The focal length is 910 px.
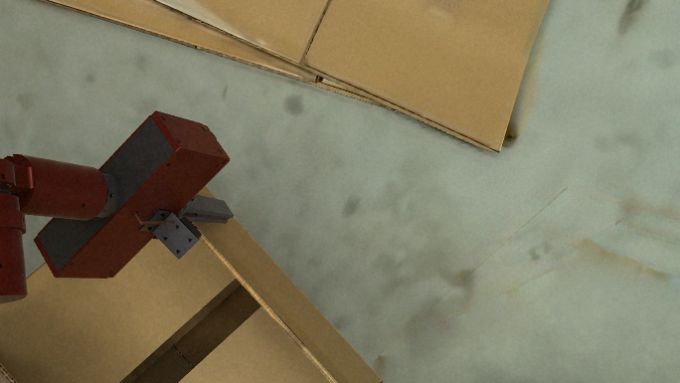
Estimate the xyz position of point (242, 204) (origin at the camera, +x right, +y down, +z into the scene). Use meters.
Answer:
(-0.132, 0.017, 1.220)

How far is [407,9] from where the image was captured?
1.26 metres

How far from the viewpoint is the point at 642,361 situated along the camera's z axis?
1.25 m

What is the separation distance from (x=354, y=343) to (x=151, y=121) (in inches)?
22.19

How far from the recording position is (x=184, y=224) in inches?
31.17

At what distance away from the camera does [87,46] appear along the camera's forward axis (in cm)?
123.2

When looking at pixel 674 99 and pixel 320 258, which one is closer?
pixel 320 258

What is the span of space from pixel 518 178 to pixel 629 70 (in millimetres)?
238

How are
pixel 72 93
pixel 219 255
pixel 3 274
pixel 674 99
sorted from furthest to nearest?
pixel 674 99, pixel 72 93, pixel 219 255, pixel 3 274

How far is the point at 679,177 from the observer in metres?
1.30

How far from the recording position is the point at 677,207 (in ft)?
4.24

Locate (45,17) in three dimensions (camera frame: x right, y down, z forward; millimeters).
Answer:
(-401, -237, 1232)

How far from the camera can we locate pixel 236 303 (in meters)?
1.19

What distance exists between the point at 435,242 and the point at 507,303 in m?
0.13

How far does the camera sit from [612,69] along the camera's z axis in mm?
1318

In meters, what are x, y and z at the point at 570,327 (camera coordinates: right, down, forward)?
(0.314, 0.186, 1.244)

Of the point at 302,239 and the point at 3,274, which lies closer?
the point at 3,274

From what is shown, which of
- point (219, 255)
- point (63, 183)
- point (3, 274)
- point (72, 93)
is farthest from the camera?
point (72, 93)

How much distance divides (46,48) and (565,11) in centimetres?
73.6

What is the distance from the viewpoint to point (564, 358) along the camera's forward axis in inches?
48.63

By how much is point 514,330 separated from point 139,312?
0.52 metres

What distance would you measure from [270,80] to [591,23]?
476 mm

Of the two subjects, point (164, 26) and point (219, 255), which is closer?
point (219, 255)
